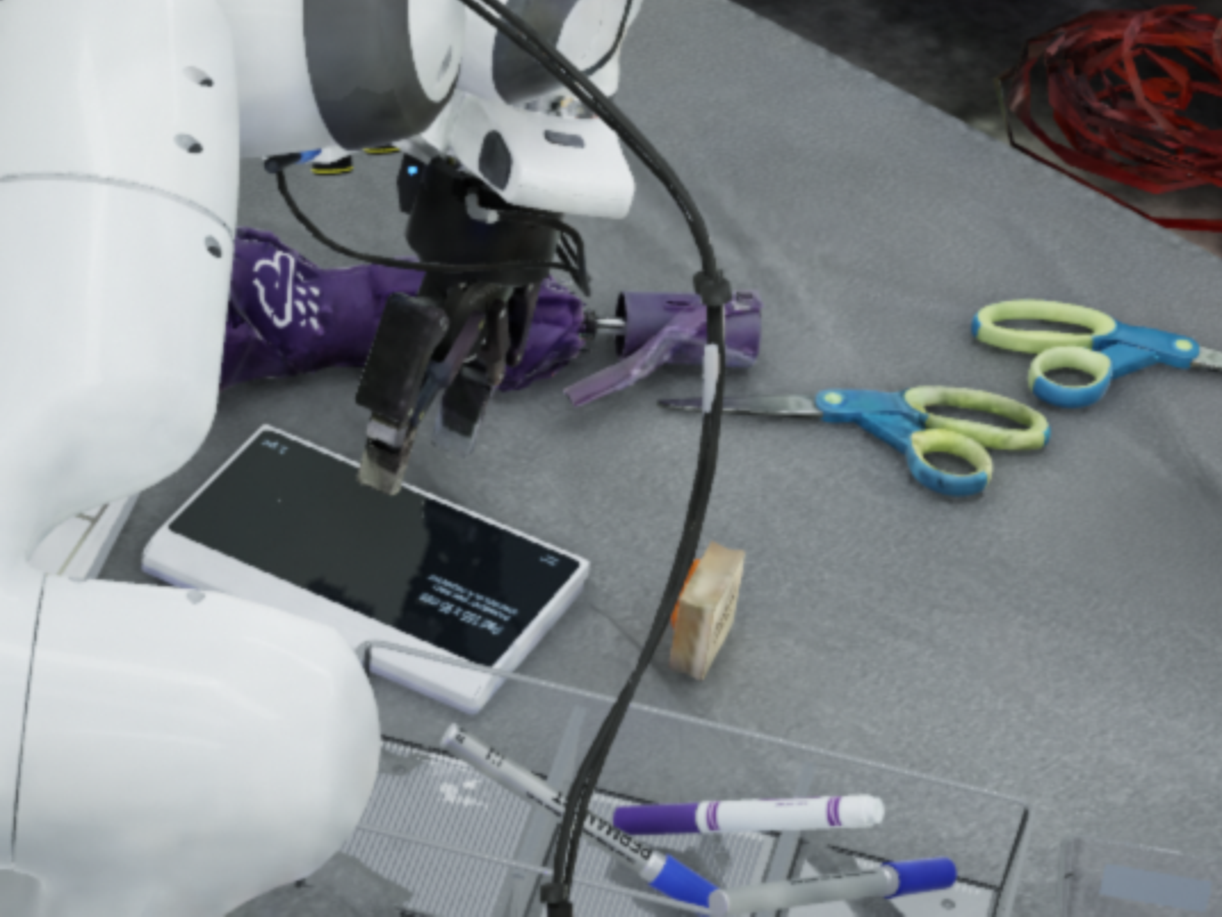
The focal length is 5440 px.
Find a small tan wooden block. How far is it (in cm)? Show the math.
Position in the image: (705, 633)
Opposite edges: (680, 672), (729, 550)
Apparent size = sqrt((729 - 680)^2 + (672 - 550)^2) = 131 px
Real size: about 6.6 cm
Distance from the camera = focal length * real size / apparent size = 5440 * 6.6 / 131 = 274.1 cm
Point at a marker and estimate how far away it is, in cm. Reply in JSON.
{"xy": [833, 886], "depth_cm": 253.3}
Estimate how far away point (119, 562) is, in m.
2.720
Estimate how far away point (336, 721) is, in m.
1.975
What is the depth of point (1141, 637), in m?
2.781
